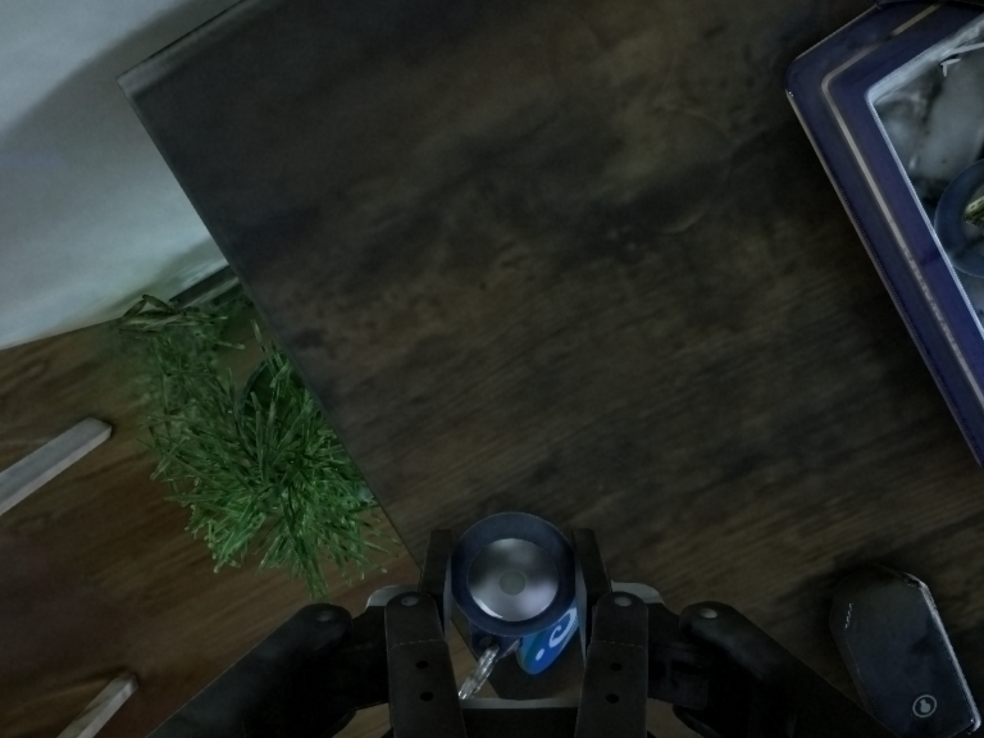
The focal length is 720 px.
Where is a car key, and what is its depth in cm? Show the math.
Position in the image: (920, 679)
Opposite edges: (852, 676), (948, 637)
Span in pixels = √((948 - 852)² + (676 - 637)²) = 104 px
True span ≈ 3.5 cm
Depth = focal length × true span / span in pixels = 720 × 3.5 / 104 = 24.2 cm
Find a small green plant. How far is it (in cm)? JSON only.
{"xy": [291, 433], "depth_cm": 59.6}
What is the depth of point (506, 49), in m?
0.220
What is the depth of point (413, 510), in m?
0.256
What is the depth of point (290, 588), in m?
1.097
